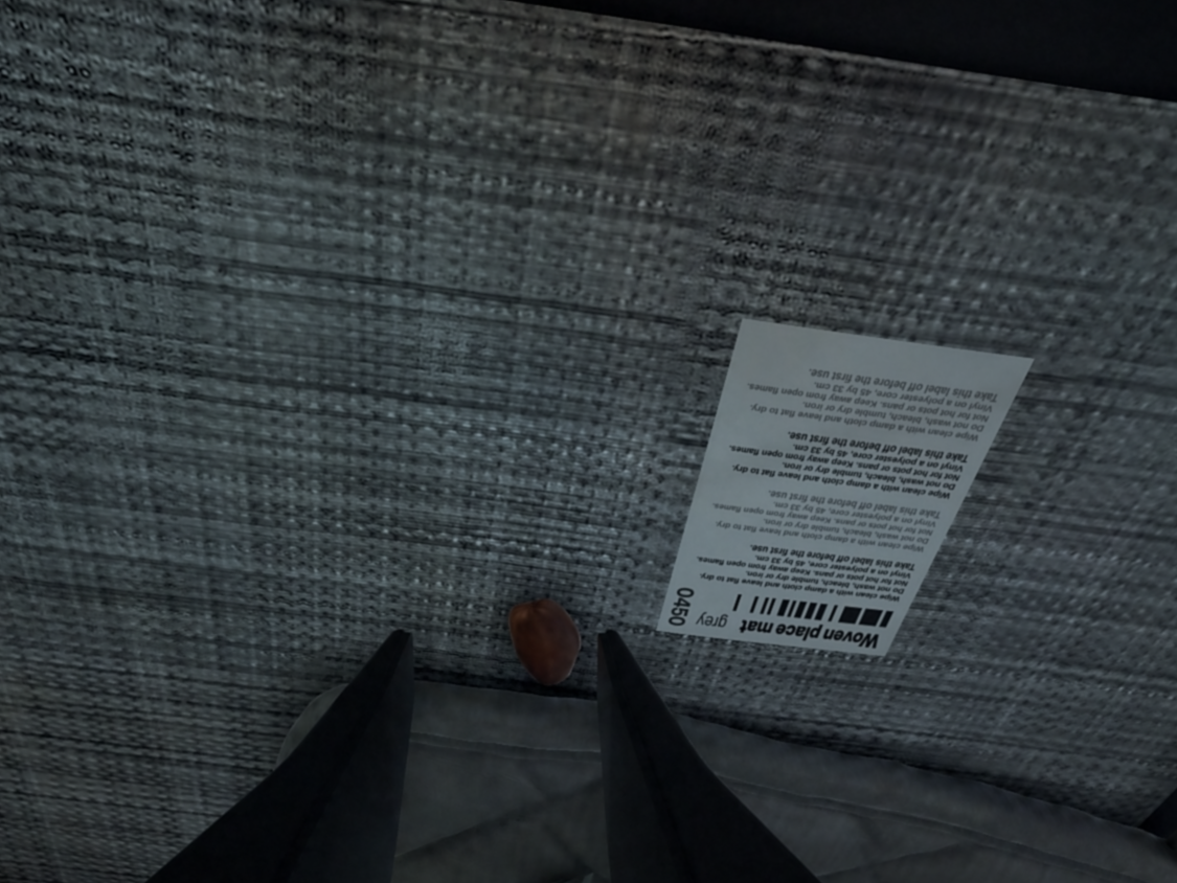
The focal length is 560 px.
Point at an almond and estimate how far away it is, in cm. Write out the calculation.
Position in the image: (541, 634)
Edge pixels: (514, 650), (579, 631)
Size in pixels = √((579 − 514)² + (650 − 631)²) = 68 px
Real size ≈ 1.2 cm
Depth = focal length × real size ÷ size in pixels = 560 × 1.2 ÷ 68 = 9.9 cm
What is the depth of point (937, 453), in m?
0.091
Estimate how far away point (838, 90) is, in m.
0.071
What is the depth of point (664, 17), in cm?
7.1
